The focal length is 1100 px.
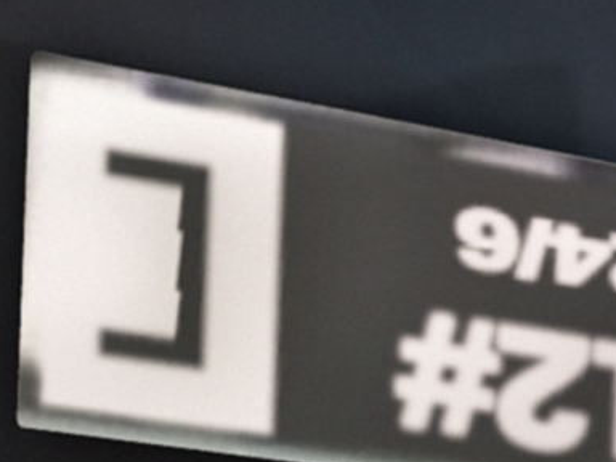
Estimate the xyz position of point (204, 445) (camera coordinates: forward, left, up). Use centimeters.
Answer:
(9.4, 0.9, -1.8)

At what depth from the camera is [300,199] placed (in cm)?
9.1

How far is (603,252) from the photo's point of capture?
0.291 feet

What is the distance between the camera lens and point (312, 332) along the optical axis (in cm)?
9.2

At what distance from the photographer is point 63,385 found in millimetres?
94

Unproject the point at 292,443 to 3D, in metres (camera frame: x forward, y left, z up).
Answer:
(0.093, 0.001, -0.018)

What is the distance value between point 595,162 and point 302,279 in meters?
0.026

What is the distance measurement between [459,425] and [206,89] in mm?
35

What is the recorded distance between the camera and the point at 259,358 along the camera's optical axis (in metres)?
0.092

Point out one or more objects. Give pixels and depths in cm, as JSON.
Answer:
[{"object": "small box", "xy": [366, 255], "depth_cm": 9.1}]

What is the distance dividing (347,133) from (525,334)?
22 mm

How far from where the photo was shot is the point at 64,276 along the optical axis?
0.307 ft

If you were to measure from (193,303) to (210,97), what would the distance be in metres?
0.017

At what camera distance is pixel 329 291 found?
0.299ft

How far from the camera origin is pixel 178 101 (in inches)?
3.59
